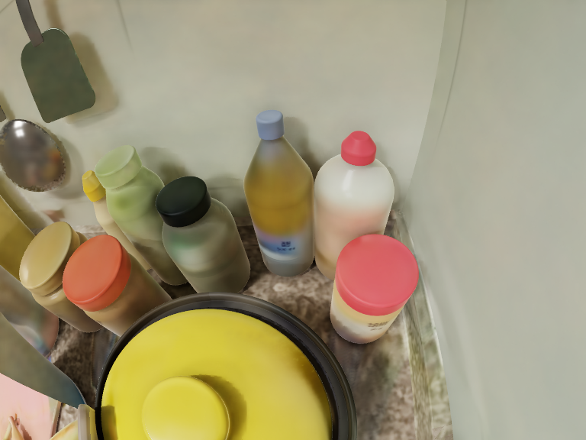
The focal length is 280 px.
The scene depth at the hanging spatula at 46,72 is 16.6 cm.
The camera is separated from the hanging ladle at 27,159 by 22.8 cm.
The blue-capped bottle at 281,211 lies at roughly 25.2 cm from the camera.
Of the surface at 143,217 and the orange-lidded jar at 103,292, the camera is closer to the orange-lidded jar at 103,292.
The estimated distance from the blue-capped bottle at 281,211 to the hanging spatula at 46,72 is 28.2 cm.
